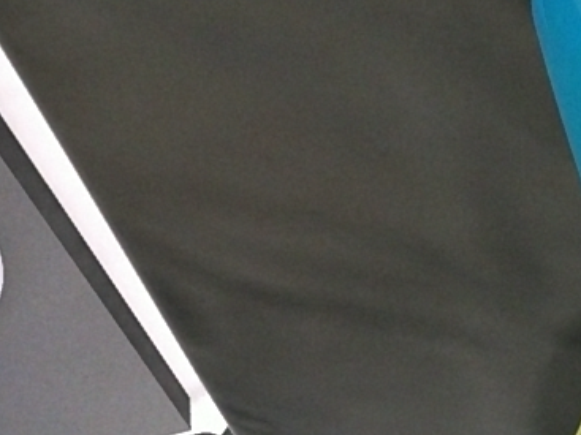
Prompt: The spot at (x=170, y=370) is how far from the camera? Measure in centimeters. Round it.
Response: The camera is 53 centimeters from the spot at (x=170, y=370).

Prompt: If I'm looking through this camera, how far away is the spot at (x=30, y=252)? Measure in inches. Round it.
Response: 17 inches.

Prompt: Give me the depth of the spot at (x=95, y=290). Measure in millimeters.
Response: 453 millimeters.

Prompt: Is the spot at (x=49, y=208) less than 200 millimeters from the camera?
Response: no

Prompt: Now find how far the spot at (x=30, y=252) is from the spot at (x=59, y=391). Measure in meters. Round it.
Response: roughly 0.11 meters

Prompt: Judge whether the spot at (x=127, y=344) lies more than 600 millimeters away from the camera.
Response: no

